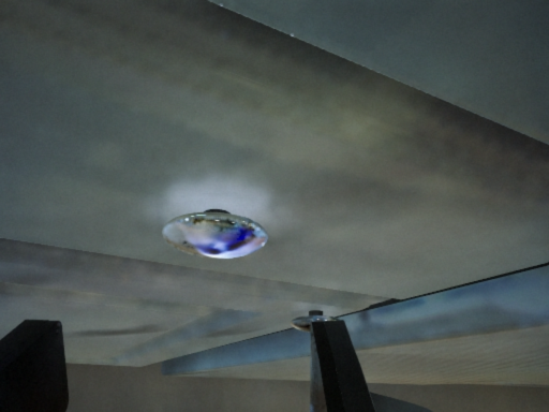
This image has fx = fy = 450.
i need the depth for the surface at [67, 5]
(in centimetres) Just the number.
7.3
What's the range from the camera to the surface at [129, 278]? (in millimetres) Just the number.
219
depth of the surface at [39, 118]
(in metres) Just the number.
0.096
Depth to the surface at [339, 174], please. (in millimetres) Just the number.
117
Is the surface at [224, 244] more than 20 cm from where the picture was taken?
No.
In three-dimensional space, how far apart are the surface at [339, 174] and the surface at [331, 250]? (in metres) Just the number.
0.063
